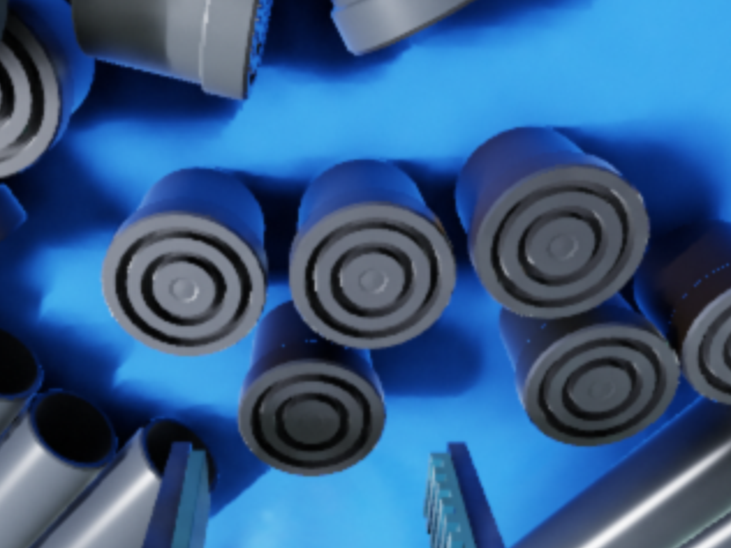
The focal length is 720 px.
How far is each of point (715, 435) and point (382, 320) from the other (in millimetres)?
95

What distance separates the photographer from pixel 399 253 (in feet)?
0.46

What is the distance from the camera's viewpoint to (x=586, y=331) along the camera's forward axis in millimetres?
151

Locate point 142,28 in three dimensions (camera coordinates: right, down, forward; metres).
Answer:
(-0.037, -0.041, 0.117)

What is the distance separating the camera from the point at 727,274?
0.15m

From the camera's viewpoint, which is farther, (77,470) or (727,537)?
(727,537)

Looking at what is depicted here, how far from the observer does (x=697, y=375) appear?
15.8 cm

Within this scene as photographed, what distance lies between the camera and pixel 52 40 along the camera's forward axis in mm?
119

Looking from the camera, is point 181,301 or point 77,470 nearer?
point 181,301

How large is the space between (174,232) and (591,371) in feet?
0.30

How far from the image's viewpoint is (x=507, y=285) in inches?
5.77

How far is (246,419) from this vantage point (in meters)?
0.15

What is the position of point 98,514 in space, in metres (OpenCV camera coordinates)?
(-0.069, 0.062, 0.176)

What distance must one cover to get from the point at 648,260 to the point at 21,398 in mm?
151

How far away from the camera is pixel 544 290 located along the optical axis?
145mm

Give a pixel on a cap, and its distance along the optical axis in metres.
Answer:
(311, 403), 0.154 metres

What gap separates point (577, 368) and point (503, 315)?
0.03 m
